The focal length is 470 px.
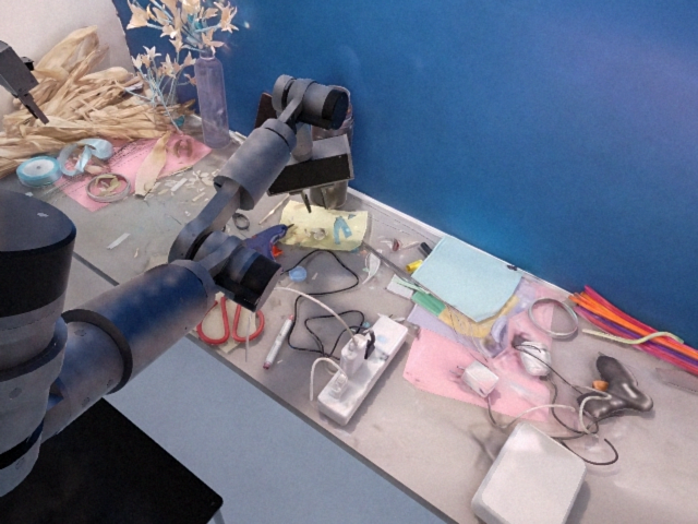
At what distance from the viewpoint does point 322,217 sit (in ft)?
3.343

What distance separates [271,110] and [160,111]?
330 mm

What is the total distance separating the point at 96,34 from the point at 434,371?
3.676 ft

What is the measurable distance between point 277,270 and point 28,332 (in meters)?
0.326

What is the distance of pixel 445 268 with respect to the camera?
3.051 ft

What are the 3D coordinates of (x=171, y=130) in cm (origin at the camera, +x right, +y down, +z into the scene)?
(-44.2, -32.8, 117.4)

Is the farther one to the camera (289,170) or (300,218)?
(300,218)

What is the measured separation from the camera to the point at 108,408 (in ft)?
3.617

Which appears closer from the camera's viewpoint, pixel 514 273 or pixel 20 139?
pixel 514 273

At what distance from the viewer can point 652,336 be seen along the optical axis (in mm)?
832

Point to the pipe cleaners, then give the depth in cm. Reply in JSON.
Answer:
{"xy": [626, 325], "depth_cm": 85.2}

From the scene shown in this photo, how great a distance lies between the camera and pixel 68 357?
286mm

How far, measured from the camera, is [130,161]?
1.111 meters

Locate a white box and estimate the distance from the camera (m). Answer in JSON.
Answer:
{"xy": [516, 491], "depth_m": 0.619}

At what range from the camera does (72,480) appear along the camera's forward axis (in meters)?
0.989

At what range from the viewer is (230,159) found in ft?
1.889

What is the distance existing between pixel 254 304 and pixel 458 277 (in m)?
0.524

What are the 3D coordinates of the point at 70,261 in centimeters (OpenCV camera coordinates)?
(-12.7, 0.0, 21.5)

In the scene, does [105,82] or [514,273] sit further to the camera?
[105,82]

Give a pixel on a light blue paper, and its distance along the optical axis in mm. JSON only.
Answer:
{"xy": [452, 265], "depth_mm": 936}
